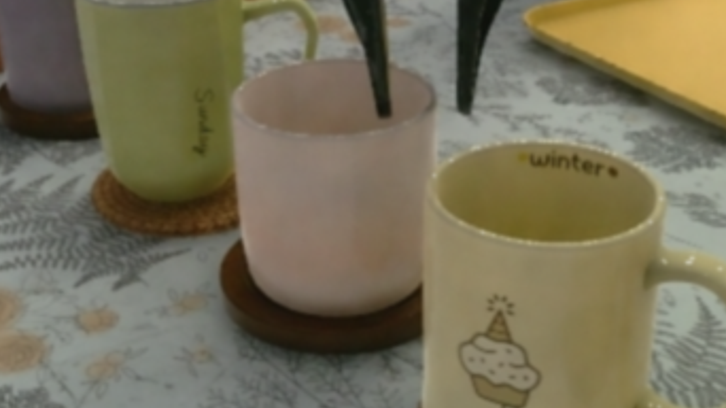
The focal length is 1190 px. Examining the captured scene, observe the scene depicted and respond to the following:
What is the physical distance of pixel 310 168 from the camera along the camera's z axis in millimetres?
474

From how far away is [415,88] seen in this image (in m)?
0.526

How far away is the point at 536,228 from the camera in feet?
1.512

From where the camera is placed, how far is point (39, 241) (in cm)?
59.8

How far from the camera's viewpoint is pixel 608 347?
398 mm

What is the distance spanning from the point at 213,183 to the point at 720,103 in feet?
1.037

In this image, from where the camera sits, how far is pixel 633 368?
16.20 inches

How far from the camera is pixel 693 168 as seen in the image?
2.156ft

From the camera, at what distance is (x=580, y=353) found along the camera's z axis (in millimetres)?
395

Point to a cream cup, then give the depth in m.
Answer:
[519,379], 0.401 m

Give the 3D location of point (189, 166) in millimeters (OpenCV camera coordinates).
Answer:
(-87, -19, 596)

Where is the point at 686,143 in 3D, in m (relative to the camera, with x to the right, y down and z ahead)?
(0.184, -0.035, 0.686)

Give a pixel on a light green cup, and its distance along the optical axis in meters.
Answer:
(166, 113), 0.577 meters

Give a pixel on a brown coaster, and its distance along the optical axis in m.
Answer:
(49, 126), 0.700 m
